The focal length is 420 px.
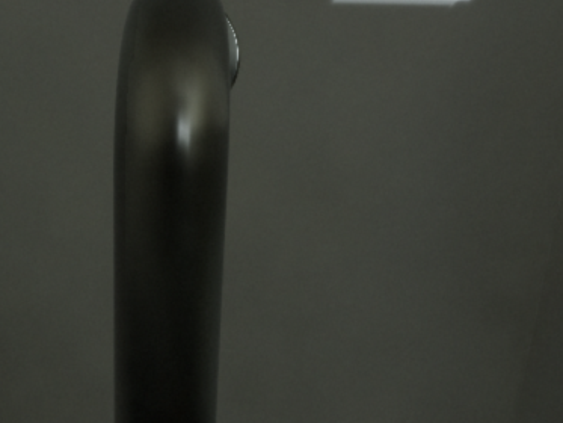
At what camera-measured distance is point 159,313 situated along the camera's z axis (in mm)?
59

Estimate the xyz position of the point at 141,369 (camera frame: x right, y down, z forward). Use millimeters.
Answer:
(-21, 24, 59)

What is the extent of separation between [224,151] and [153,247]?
0.018 metres

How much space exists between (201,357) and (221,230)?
0.78 inches

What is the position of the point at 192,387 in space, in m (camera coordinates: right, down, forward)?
(-0.013, 0.027, 0.062)

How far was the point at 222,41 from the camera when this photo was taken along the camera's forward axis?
68mm

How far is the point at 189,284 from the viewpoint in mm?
60

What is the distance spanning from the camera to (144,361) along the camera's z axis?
59 mm

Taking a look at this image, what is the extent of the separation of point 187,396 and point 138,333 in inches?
0.50

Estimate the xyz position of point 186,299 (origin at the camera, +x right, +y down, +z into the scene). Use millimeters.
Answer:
(-14, 13, 60)

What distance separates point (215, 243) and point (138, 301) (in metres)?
0.014

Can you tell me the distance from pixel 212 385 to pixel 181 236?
0.085 ft

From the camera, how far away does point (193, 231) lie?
0.060 meters

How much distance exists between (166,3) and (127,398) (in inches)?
2.39

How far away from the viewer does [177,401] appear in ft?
0.199

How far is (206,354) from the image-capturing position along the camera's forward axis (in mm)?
63

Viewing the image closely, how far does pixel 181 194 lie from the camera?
0.059m

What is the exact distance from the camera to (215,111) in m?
0.062
